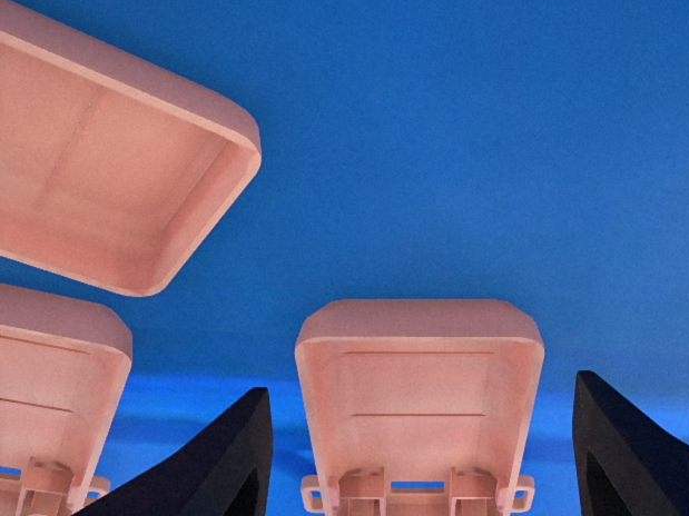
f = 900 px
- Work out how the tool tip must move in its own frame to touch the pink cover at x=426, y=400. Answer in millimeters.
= right 1, down 11, forward 15
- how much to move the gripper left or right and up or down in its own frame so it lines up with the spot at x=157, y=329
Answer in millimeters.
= left 49, up 13
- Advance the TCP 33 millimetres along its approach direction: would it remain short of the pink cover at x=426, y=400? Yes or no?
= no
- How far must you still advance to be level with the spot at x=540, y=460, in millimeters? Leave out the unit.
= 29
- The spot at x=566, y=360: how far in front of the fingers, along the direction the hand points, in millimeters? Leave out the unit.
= 11
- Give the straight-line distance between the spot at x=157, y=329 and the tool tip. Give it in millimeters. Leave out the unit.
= 51
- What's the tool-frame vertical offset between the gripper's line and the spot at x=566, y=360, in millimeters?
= up 2
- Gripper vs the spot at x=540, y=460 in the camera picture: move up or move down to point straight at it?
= down
